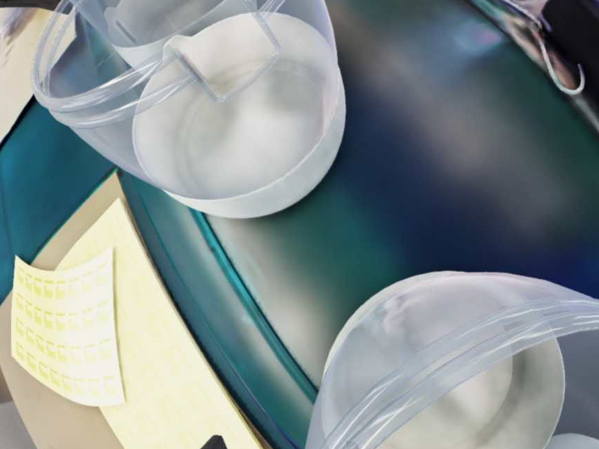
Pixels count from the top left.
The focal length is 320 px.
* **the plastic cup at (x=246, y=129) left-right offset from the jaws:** left 1.9cm
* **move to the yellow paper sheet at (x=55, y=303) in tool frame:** left 27.9cm; down 4.9cm; forward 14.1cm
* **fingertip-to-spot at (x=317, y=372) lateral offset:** right 0.6cm
